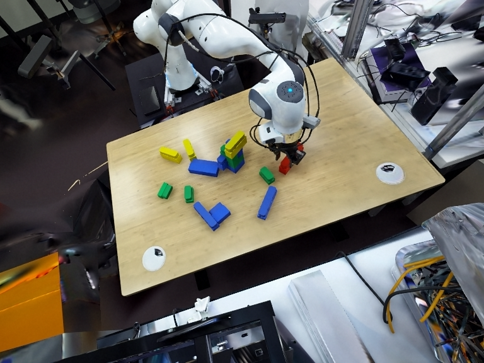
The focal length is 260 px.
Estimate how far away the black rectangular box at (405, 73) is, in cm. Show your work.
Real size ≈ 9.8 cm
Edge pixels: (401, 88), (408, 65)
Size in the image = √((408 − 401)² + (88 − 65)²) = 24 px
Depth = focal length × real size / size in the image = 260 × 9.8 / 24 = 106.2 cm
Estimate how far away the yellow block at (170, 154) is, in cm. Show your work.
Real size ≈ 10.9 cm
Edge pixels: (159, 151), (182, 159)
Size in the image = √((182 − 159)² + (159 − 151)²) = 24 px
Depth = focal length × real size / size in the image = 260 × 10.9 / 24 = 118.1 cm
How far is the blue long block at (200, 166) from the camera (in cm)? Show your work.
Real size ≈ 13.1 cm
Edge pixels: (189, 165), (219, 169)
Size in the image = √((219 − 189)² + (169 − 165)²) = 30 px
Depth = focal length × real size / size in the image = 260 × 13.1 / 30 = 113.5 cm
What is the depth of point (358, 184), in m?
0.95
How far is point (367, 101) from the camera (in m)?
1.11
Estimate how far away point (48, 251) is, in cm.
197.4
